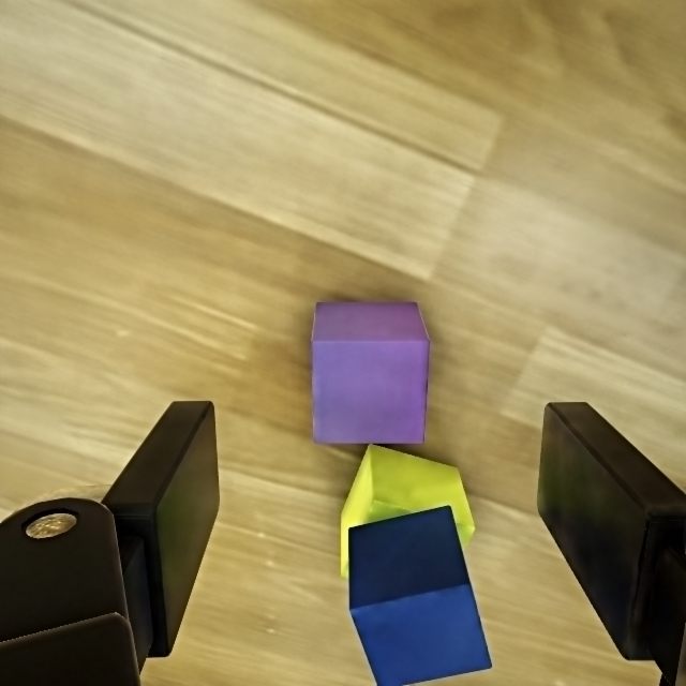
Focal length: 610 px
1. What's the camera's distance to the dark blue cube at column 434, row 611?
About 4.9 inches from the camera.
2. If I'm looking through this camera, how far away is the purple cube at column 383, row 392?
That's 5.3 inches.
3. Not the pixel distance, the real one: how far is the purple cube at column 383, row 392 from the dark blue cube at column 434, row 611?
Approximately 1.8 inches.
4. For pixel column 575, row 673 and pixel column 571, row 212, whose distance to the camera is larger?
Pixel column 575, row 673, by depth.
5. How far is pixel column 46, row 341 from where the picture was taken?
6.2 inches, roughly.
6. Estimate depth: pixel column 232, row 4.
Approximately 5.0 inches.
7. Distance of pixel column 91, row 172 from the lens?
Roughly 5.5 inches.
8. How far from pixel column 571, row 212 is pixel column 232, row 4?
approx 3.5 inches
